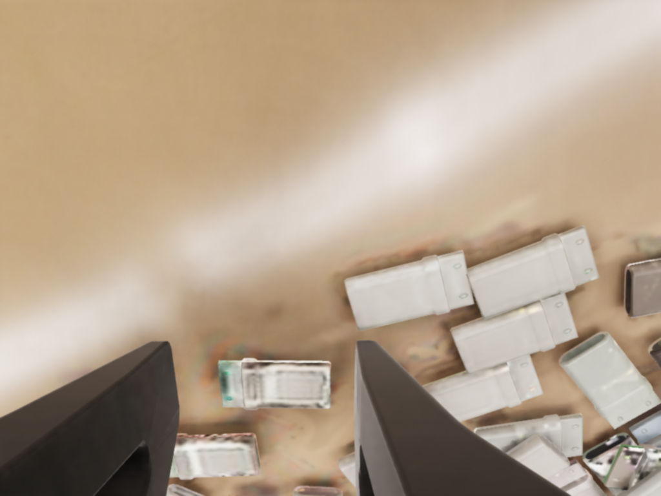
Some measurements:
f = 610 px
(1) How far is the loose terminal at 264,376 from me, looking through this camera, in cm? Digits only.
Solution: 9.0
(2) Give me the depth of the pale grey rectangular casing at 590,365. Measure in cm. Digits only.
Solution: 9.0
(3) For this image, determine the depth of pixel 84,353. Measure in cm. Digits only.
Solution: 9.4
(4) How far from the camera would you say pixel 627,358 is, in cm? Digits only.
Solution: 9.0
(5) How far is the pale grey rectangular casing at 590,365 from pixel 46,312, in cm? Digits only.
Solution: 8.1
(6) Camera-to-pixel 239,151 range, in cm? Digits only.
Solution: 8.0
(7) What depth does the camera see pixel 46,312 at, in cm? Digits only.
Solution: 9.1
